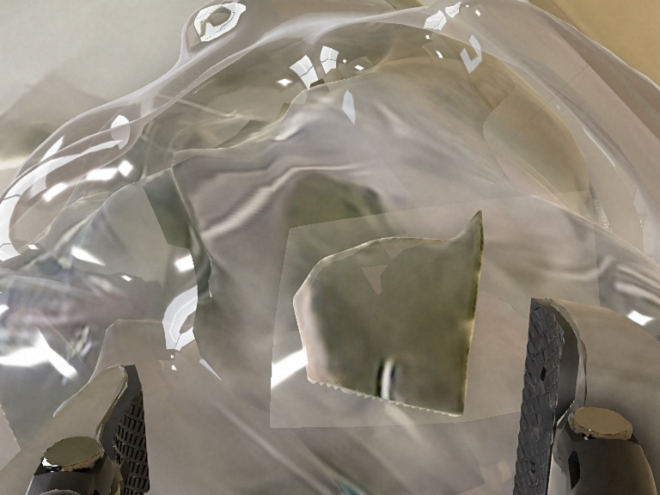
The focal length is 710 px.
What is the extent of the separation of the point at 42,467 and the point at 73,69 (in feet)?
1.052

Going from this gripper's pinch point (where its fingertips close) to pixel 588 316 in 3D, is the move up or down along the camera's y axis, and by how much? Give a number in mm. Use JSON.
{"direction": "up", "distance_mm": 18}

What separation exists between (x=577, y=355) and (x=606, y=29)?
13.82 inches

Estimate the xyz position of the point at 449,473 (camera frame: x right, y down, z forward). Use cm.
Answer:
(3.9, 7.3, 23.1)

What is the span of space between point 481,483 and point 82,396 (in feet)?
0.491

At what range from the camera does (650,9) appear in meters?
0.367

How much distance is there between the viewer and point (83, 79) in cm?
37.3

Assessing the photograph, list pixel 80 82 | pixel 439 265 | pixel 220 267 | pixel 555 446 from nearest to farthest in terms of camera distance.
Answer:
pixel 555 446, pixel 439 265, pixel 220 267, pixel 80 82

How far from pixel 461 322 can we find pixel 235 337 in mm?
71

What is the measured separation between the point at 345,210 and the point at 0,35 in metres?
0.247

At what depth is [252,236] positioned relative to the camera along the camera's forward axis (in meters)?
0.239

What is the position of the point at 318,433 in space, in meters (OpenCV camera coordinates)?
(-0.004, 0.060, 0.228)

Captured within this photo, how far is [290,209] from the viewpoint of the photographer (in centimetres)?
23.8

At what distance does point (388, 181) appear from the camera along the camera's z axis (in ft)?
0.790

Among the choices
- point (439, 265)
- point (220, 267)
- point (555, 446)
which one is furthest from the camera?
point (220, 267)

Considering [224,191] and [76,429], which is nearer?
[76,429]

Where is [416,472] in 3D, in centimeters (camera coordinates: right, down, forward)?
(2.8, 7.3, 23.1)

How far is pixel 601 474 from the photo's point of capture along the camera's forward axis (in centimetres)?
8.0

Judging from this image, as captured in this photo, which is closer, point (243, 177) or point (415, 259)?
point (415, 259)

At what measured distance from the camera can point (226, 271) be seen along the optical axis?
23.5 centimetres

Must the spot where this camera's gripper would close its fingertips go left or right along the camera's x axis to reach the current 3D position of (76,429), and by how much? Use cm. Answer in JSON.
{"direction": "left", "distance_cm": 4.2}

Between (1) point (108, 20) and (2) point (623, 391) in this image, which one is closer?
(2) point (623, 391)

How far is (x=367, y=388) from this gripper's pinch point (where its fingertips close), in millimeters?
49

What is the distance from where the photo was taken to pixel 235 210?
9.34 inches

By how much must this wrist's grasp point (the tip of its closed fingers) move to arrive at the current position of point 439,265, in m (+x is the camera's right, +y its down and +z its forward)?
(0.032, -0.023, 0.061)

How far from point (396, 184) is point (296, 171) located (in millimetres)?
34

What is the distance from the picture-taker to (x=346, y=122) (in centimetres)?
25.0
